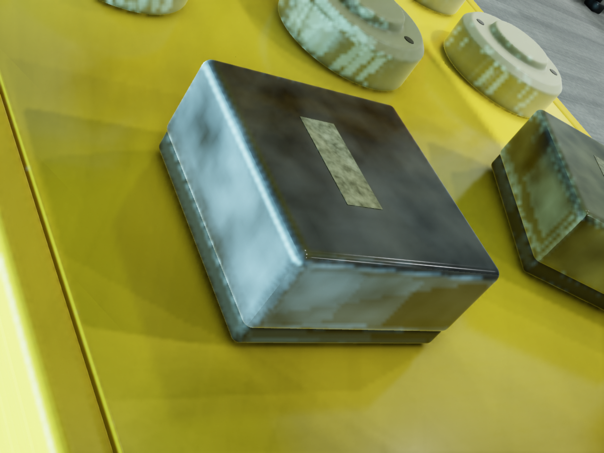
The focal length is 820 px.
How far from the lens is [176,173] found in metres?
0.315

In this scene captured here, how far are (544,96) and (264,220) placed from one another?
0.379 m

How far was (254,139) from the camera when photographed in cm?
28.2

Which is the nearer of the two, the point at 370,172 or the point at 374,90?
the point at 370,172

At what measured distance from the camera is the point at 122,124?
331 mm

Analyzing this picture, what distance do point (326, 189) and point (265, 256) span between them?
0.122 feet

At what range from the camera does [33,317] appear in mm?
241

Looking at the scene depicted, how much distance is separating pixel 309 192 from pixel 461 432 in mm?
111

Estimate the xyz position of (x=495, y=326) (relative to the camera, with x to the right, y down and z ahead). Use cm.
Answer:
(8.8, 4.6, 37.5)

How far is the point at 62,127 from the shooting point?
30.9 cm

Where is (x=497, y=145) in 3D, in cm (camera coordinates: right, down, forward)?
(12.6, -5.2, 53.1)

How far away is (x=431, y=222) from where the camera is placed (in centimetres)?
30.8

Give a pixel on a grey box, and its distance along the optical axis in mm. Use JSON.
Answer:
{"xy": [281, 185], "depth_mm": 270}

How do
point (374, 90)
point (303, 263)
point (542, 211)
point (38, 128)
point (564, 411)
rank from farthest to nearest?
1. point (374, 90)
2. point (542, 211)
3. point (564, 411)
4. point (38, 128)
5. point (303, 263)

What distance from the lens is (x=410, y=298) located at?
0.296 m

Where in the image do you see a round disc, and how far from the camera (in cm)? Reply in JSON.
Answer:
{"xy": [527, 71], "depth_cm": 57.5}

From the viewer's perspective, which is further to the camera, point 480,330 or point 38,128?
point 480,330

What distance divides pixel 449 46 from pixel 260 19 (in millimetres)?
182

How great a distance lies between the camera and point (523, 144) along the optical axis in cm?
47.2
